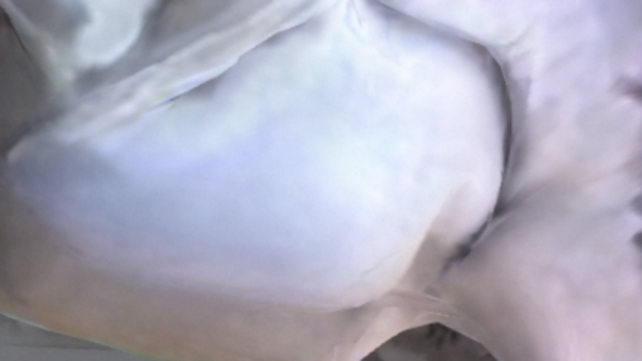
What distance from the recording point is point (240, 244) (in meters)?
0.099

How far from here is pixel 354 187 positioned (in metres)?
0.094

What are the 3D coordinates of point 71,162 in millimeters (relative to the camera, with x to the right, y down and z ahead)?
(-19, -1, 99)

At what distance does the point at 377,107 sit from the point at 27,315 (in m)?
0.045

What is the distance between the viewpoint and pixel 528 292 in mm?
105

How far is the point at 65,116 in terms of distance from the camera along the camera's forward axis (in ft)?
0.318

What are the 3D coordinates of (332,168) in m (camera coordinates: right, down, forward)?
(0.001, -0.001, 0.093)

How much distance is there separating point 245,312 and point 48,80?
25 millimetres

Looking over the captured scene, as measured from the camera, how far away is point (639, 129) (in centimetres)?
10.2

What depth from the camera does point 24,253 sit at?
0.108 meters

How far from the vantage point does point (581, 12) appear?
0.315ft

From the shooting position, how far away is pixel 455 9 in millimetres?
94
